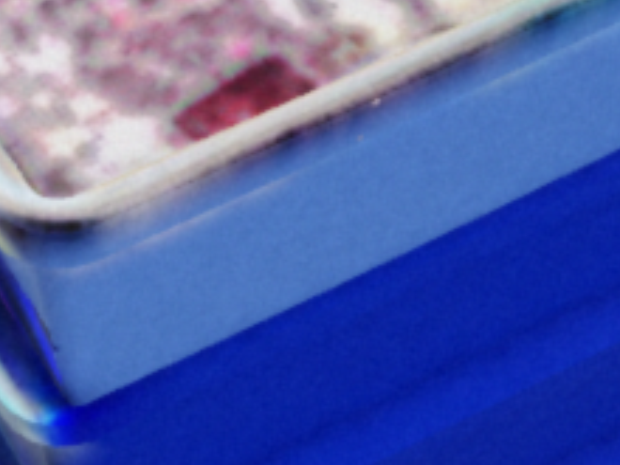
deeper object, point (4, 441) vs point (288, 153) = point (4, 441)
d(point (4, 441), the stacked blue crates at pixel (410, 418)) (cm) = 20.6
point (336, 384) camera range (cm) = 116.8
distance camera to the stacked blue crates at pixel (410, 418) (cm) = 121.4
camera range gap point (539, 322) over point (384, 167) (cm) = 23.4
depth of point (412, 105) (cm) = 95.5
point (576, 429) z distance from camera (cm) = 135.5
